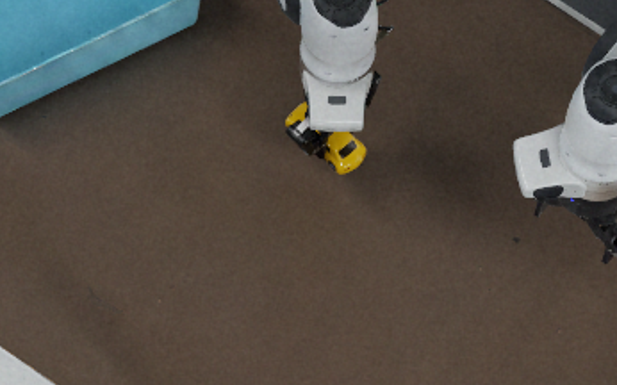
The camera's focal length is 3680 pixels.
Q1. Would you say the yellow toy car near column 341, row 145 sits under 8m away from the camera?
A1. Yes.

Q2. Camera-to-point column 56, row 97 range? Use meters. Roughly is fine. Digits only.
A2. 4.6

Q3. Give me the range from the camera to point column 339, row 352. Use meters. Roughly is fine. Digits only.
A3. 4.5

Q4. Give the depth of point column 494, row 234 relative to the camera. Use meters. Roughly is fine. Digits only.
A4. 4.5

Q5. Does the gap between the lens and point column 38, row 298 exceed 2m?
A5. Yes.

